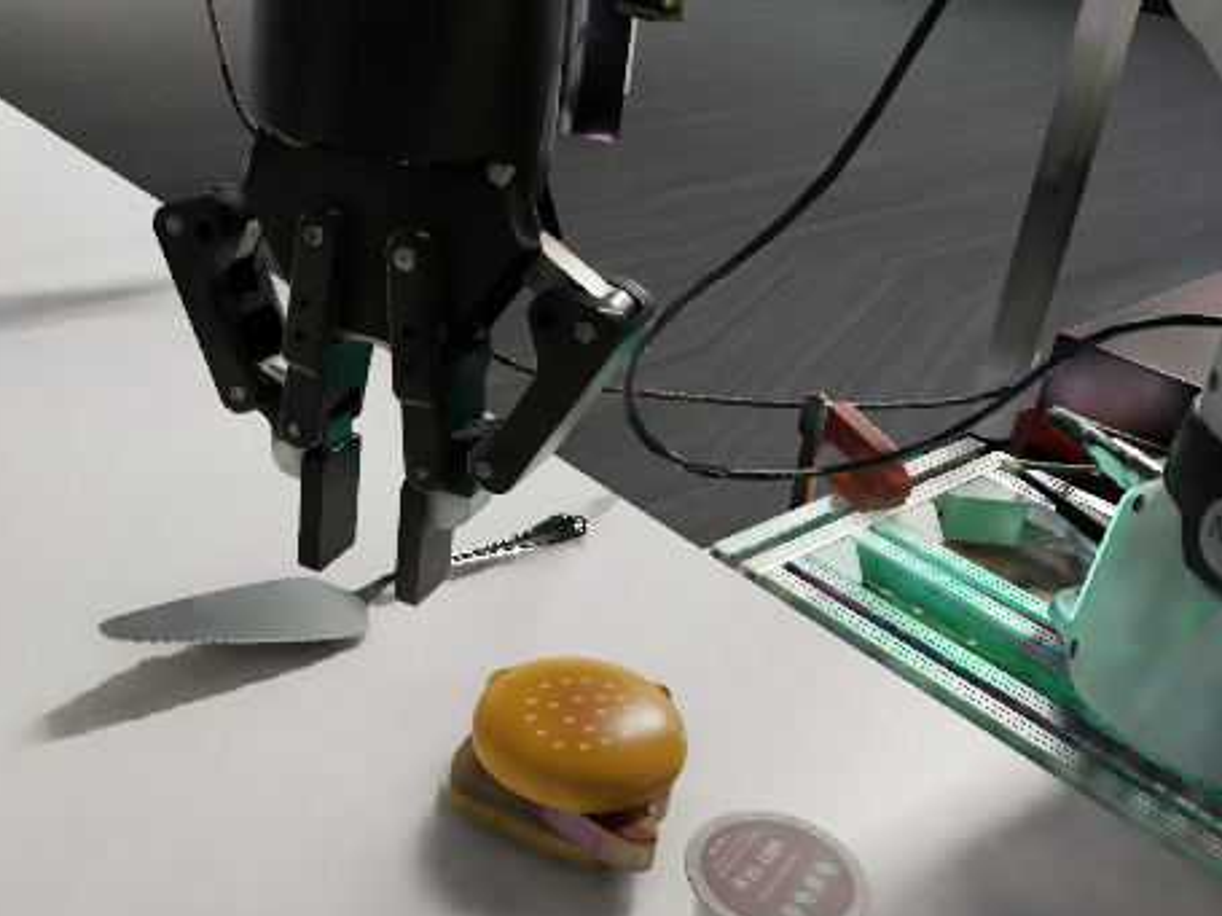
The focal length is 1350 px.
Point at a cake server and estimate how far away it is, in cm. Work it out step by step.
Location: (299, 619)
Opposite edges: (107, 618), (370, 606)
Apparent size = sqrt((370 - 107)**2 + (618 - 606)**2) = 263 px
True size ~ 10.7 cm
Distance = focal length * true size / apparent size = 1350 * 10.7 / 263 = 54.9 cm
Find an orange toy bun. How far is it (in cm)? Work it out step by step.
Location: (602, 764)
Opposite edges: (472, 719), (687, 749)
Apparent size = sqrt((687 - 472)**2 + (749 - 719)**2) = 217 px
True size ~ 7.0 cm
Distance = focal length * true size / apparent size = 1350 * 7.0 / 217 = 43.5 cm
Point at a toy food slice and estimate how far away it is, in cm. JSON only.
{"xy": [492, 807], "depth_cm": 44.1}
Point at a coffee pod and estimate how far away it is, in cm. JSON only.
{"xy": [804, 890], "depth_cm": 36.6}
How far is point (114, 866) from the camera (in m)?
0.422
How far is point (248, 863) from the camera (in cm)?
42.6
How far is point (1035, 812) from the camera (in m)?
0.465
